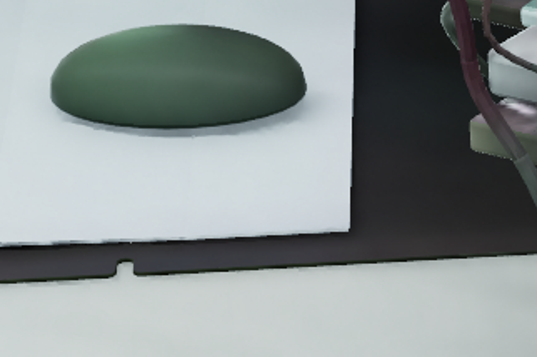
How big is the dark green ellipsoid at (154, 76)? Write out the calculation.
Physical span ≈ 9.4 cm
Edges: (50, 76), (305, 76)
Span in the image = 305 - 50 = 255 px
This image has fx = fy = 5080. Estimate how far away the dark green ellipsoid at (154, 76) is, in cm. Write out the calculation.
Depth = focal length · physical span / span in the image = 5080 · 9.4 / 255 = 187.3 cm
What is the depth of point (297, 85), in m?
1.862
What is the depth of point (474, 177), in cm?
182.0
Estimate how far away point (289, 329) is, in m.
1.724
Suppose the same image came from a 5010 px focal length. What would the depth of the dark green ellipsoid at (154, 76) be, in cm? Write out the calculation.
Depth = focal length · physical span / span in the image = 5010 · 9.4 / 255 = 184.7 cm
